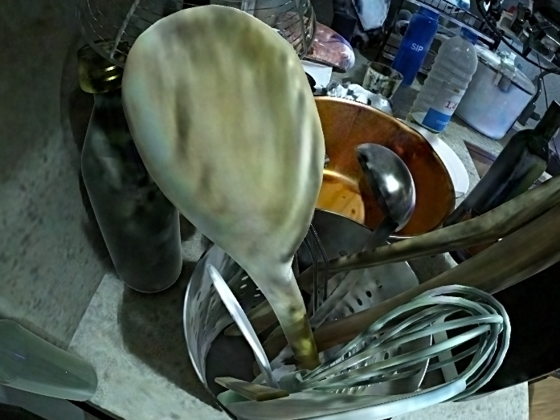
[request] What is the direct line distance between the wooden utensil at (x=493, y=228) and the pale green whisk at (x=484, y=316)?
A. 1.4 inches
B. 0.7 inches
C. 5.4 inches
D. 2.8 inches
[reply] A.
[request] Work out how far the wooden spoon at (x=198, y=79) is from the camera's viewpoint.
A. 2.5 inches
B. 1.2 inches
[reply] A.
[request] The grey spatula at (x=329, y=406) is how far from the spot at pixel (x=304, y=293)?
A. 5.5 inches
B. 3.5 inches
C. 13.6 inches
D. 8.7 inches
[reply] B.
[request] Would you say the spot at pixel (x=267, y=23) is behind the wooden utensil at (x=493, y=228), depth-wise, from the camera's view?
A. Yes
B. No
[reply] A.
